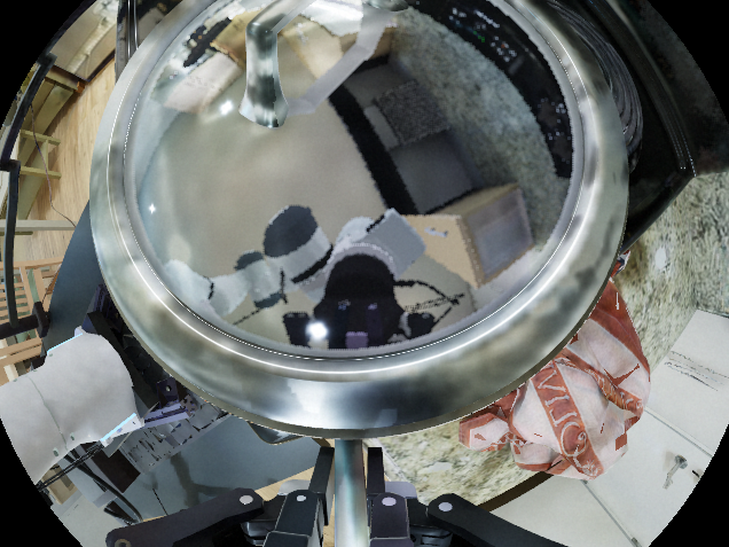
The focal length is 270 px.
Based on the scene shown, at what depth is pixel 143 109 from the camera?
9.7 cm

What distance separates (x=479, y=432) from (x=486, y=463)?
104mm

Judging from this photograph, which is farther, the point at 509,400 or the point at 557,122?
the point at 509,400

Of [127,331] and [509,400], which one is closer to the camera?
[509,400]

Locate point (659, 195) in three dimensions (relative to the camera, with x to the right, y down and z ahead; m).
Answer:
(0.308, -0.082, 0.151)

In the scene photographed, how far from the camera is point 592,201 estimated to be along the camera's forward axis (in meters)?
0.087

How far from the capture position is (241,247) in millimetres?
93

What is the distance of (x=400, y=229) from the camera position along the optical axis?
0.295ft

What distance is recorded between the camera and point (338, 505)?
91mm

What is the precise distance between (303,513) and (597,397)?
0.210 m

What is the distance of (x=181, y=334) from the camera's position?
0.094m

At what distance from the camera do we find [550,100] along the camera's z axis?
0.088 meters

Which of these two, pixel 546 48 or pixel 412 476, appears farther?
pixel 412 476

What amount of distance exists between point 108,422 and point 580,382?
0.511 metres

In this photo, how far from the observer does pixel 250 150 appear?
8.7 centimetres

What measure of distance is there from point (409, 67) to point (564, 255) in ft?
0.316

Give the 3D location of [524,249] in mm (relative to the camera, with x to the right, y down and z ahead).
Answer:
(63, -10, 94)
